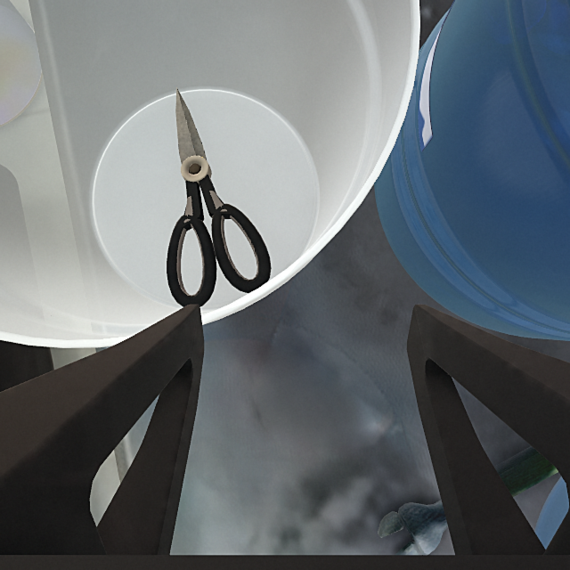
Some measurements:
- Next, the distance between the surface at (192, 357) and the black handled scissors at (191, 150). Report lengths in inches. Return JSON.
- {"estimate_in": 12.4}
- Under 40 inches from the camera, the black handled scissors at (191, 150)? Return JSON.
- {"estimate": true}
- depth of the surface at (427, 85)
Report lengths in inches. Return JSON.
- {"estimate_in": 9.9}
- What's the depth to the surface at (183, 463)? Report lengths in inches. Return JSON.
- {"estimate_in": 3.7}
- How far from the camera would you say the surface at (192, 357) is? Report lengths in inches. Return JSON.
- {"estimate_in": 4.0}
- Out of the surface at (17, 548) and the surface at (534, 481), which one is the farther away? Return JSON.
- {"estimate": "surface at (534, 481)"}
